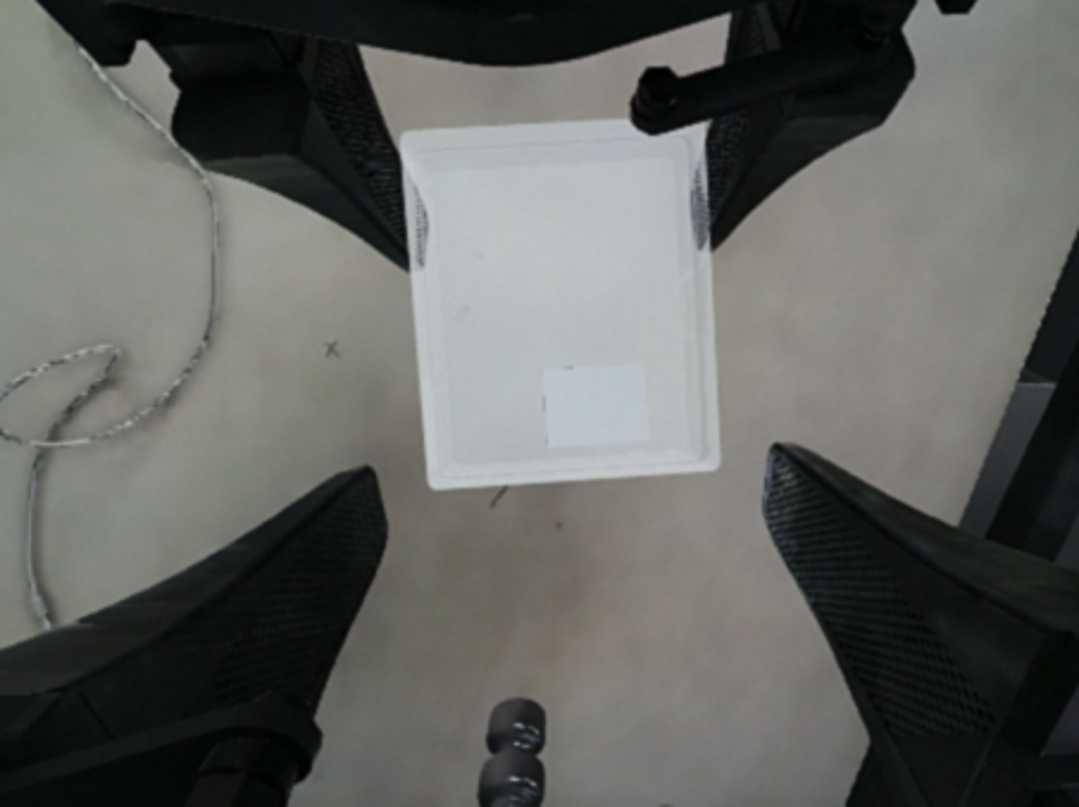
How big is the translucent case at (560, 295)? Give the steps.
Real span ≈ 10.6 cm
Edge pixels: (551, 123), (571, 480)
Span in pixels = √((571 − 551)² + (480 − 123)²) = 358 px
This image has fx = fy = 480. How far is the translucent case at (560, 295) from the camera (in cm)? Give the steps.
Depth = focal length × real span / span in pixels = 480 × 10.6 / 358 = 14.2 cm
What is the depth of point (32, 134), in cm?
21.8
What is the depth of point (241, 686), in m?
0.071
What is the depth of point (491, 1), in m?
0.066
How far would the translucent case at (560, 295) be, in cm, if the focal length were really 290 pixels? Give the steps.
Depth = focal length × real span / span in pixels = 290 × 10.6 / 358 = 8.6 cm
